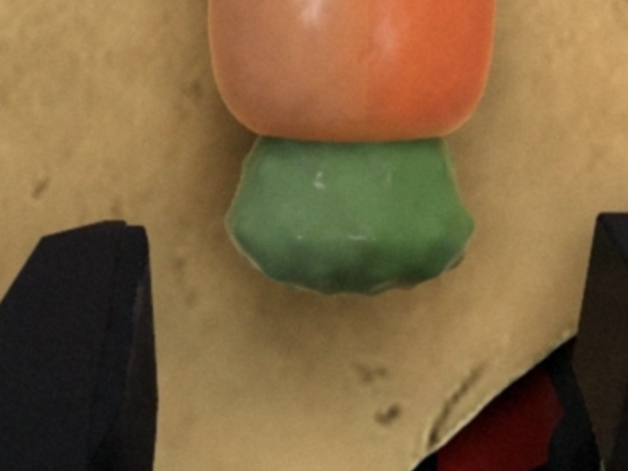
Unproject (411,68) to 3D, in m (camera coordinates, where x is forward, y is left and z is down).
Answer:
(0.138, -0.012, -0.020)

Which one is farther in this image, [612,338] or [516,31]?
[516,31]

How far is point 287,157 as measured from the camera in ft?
0.48

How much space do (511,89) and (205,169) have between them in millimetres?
47

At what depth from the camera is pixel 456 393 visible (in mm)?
176

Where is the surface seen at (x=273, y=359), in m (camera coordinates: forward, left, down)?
(0.176, 0.006, 0.019)

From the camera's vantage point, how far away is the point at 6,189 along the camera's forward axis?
173 millimetres

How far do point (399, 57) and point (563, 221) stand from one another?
5.0 cm

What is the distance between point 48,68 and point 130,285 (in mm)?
74

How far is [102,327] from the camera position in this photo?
0.10 metres

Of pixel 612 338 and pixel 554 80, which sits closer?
pixel 612 338

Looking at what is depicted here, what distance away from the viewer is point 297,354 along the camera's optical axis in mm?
176

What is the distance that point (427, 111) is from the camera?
0.14m

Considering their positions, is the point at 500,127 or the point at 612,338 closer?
the point at 612,338

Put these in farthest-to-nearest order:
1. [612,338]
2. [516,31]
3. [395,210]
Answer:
1. [516,31]
2. [395,210]
3. [612,338]

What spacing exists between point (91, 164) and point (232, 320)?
31 millimetres

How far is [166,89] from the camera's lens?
0.564 feet

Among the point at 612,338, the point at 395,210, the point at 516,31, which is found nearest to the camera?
the point at 612,338

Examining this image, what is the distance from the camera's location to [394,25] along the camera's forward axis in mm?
136

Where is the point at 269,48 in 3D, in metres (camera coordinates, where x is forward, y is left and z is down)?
(0.139, 0.005, -0.022)

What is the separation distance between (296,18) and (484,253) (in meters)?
0.06

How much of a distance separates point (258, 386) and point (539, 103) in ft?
0.20

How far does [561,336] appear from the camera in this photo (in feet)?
0.58
